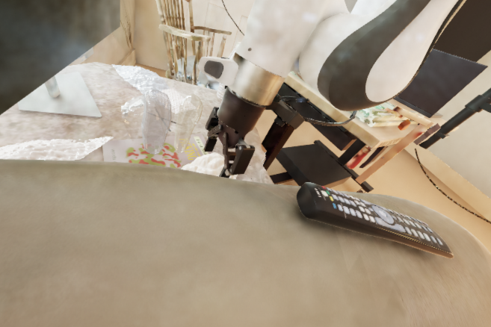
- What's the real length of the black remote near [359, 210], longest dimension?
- 19.4 cm
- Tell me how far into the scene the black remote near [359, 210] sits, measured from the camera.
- 20.1 cm
